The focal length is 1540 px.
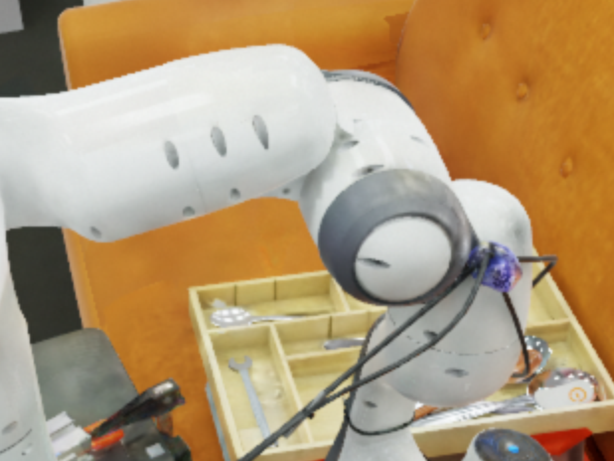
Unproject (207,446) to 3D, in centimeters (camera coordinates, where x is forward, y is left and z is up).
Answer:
(189.3, 12.3, -26.7)

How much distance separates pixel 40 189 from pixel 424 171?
0.270 meters

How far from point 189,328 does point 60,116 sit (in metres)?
1.039

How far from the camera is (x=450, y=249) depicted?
3.499ft

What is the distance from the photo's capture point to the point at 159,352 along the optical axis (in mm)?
2042

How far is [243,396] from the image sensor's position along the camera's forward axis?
1.777 meters

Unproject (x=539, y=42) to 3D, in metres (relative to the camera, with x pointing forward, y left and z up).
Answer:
(2.139, -0.317, 0.256)

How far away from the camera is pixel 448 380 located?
1.202 metres

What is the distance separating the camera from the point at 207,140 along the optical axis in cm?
104.1

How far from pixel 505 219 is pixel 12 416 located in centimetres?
40.0

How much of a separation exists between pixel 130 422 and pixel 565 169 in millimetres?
777

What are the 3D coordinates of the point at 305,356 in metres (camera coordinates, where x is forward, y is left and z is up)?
(1.789, 0.002, -0.147)

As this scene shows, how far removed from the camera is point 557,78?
6.812ft

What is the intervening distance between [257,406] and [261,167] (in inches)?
29.06

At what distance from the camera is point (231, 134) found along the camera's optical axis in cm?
104.2

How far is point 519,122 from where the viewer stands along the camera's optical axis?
2127 mm

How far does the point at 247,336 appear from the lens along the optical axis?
183.6 centimetres
